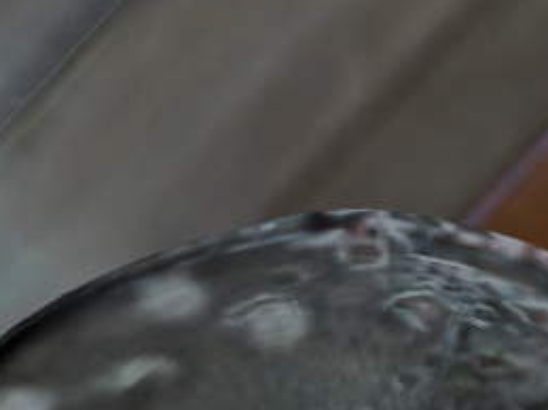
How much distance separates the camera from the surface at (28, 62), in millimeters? Estimated at 337 millimeters.
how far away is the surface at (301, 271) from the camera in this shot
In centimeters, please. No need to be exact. Roughly 10 centimeters from the viewpoint.
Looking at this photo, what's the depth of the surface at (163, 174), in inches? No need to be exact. 8 inches from the camera.
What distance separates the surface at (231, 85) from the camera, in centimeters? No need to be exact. The surface at (231, 85) sits about 19 centimeters away.
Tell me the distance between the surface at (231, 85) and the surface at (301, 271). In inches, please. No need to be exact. I get 4 inches.
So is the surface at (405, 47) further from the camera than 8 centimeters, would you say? yes
